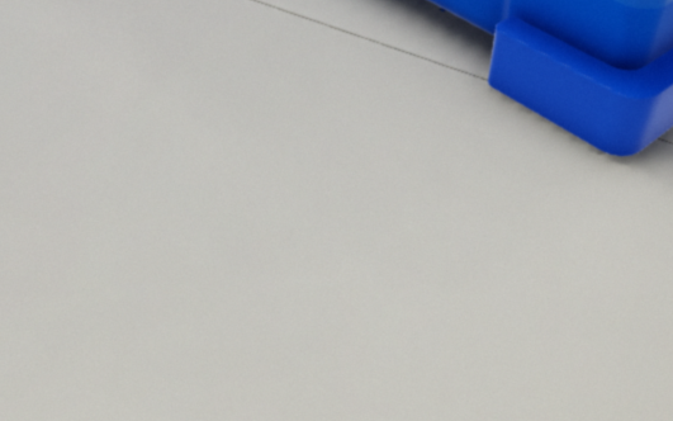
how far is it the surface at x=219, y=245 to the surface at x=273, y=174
0.023 m.
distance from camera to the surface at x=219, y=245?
0.168 m.
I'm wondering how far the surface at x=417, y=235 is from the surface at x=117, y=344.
0.060 m.
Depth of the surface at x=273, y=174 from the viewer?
0.183 m.
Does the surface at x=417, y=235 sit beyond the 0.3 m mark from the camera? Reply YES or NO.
NO.
